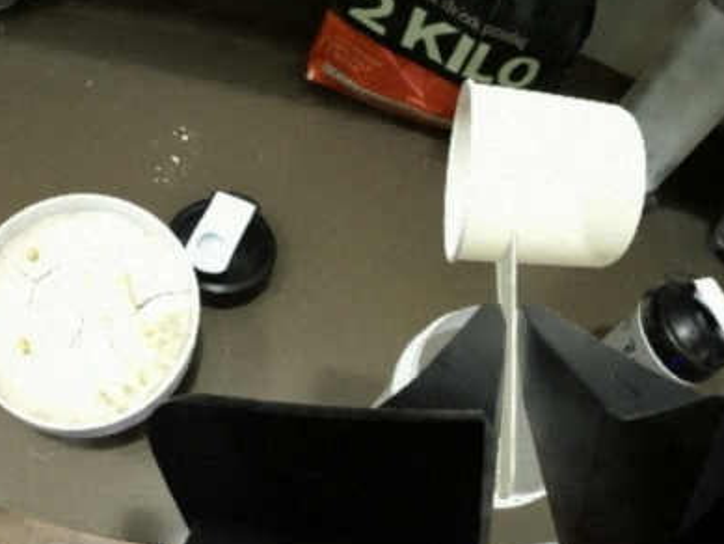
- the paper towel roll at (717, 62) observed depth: 0.442 m
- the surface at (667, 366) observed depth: 0.325 m
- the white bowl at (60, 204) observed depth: 0.309 m
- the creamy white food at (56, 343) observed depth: 0.275 m
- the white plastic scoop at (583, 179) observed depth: 0.100 m
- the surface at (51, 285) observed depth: 0.292 m
